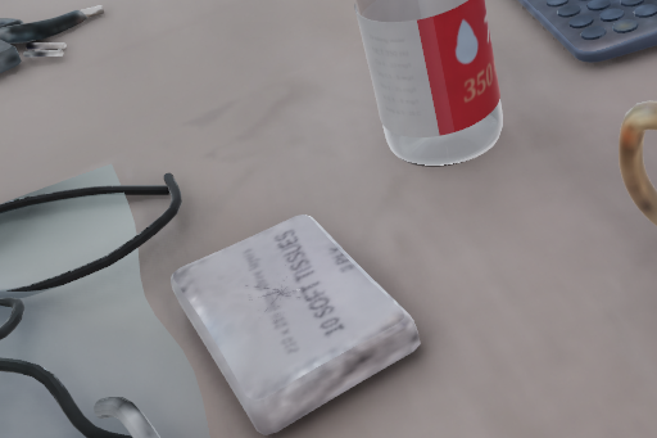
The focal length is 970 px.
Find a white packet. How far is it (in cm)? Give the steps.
Pixel: (261, 305)
Edge pixels: (213, 359), (364, 269)
Size in the image = √((364 - 213)² + (359 - 269)²) = 176 px
Physical size ≈ 6.5 cm
Distance = focal length × physical size / size in the image = 970 × 6.5 / 176 = 35.8 cm
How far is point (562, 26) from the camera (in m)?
0.55
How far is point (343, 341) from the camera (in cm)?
34.1
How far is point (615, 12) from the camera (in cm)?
54.6
